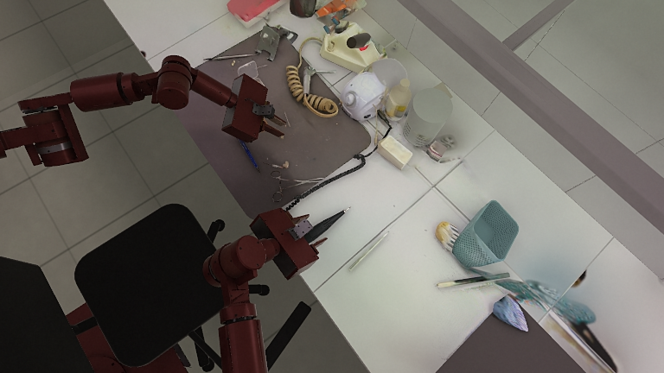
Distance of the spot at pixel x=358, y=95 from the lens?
Maybe 104.2 cm.
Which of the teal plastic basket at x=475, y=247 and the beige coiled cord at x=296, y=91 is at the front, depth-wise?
I'd say the teal plastic basket.
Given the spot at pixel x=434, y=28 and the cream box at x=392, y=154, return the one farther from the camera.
I'd go with the cream box at x=392, y=154.
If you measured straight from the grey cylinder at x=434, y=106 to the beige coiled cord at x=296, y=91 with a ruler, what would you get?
I get 36.9 cm.
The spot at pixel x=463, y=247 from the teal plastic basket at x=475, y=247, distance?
It's about 2.8 cm.
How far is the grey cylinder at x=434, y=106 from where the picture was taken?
I'd estimate 95.5 cm.
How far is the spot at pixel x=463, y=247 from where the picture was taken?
Roughly 94.1 cm from the viewpoint.
